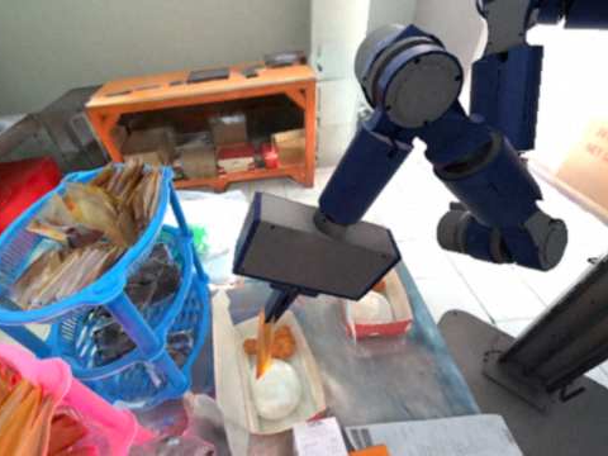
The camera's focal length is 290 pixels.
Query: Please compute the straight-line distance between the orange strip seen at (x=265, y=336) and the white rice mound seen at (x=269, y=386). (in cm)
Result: Roughly 14.3 cm.
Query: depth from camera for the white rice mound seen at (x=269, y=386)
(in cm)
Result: 47.0 cm from the camera.
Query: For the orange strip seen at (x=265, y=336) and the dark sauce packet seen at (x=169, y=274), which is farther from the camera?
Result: It would be the dark sauce packet.
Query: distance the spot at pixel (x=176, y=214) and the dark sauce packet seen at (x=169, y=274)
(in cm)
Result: Best guess: 10.4 cm.
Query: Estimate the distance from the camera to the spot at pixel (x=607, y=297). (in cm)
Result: It's roughly 75.7 cm from the lens.
